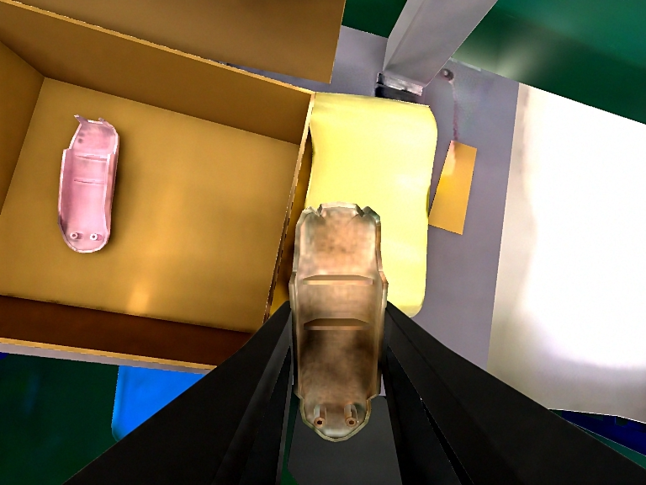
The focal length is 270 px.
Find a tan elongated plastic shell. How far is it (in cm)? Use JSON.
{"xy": [340, 381], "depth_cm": 10.5}
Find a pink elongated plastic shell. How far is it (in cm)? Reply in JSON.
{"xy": [81, 202], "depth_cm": 19.3}
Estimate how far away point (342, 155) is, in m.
0.208
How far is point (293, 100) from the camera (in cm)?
16.7
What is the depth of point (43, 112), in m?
0.196
